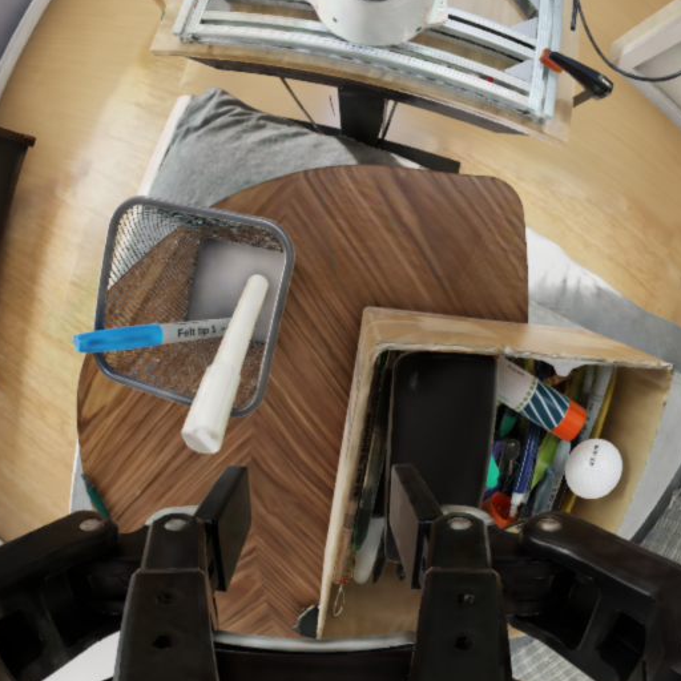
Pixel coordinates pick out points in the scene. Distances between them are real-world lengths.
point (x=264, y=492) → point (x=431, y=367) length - 19.9 cm
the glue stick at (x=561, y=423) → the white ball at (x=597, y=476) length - 4.6 cm
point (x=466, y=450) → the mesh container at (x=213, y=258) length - 21.6 cm
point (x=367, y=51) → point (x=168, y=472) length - 50.5 cm
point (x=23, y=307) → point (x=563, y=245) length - 211.2 cm
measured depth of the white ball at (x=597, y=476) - 20.9 cm
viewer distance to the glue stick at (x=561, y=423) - 22.3 cm
